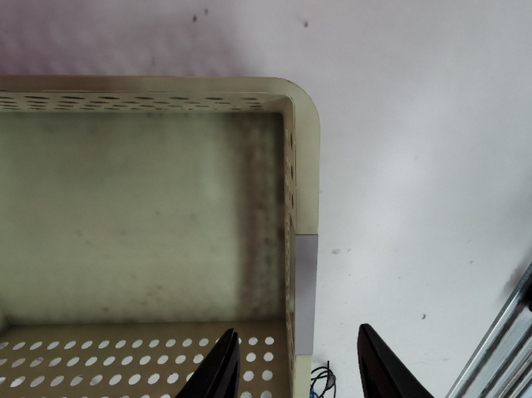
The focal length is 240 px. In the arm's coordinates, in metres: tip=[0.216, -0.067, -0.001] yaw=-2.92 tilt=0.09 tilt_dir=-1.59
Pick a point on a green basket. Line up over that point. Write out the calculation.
Green basket: pixel (195, 253)
Where the gripper would land: (291, 256)
Gap right in the picture ~ -0.083 m
Gap up in the picture ~ -0.024 m
Picture right, in the arm's axes = (cos(yaw), sin(yaw)) = (cos(-2.92), sin(-2.92)) = (-0.976, -0.220)
Picture up, in the arm's axes = (-sin(yaw), cos(yaw)) = (0.220, -0.976)
Move = gap right * picture right + gap up * picture up = -0.083 * (-0.976, -0.220) + (-0.024) * (0.220, -0.976) = (0.076, 0.042) m
New position = tip + move = (0.216, -0.067) + (0.076, 0.042) = (0.292, -0.025) m
Length of the move = sqrt(0.076**2 + 0.042**2) = 0.087 m
Lined up before moving (within 0.02 m)? 0.087 >= 0.02, so no
